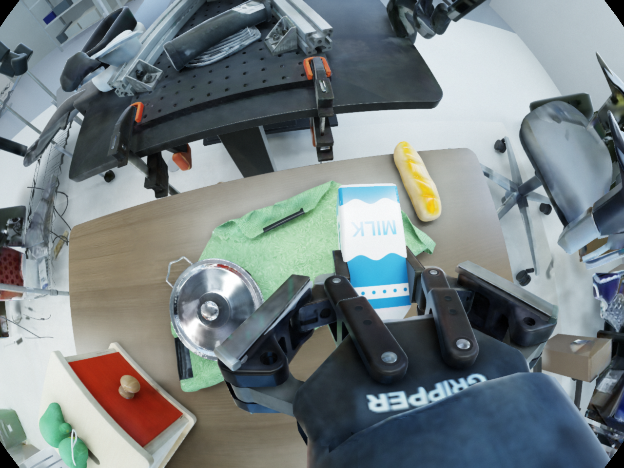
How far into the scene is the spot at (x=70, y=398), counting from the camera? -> about 13.2 cm
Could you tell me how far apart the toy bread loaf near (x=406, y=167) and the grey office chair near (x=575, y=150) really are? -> about 82.2 cm
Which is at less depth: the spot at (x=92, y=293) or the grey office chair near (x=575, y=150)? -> the spot at (x=92, y=293)
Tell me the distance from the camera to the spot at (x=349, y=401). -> about 6.1 cm
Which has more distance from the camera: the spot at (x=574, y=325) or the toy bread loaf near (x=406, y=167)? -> the spot at (x=574, y=325)
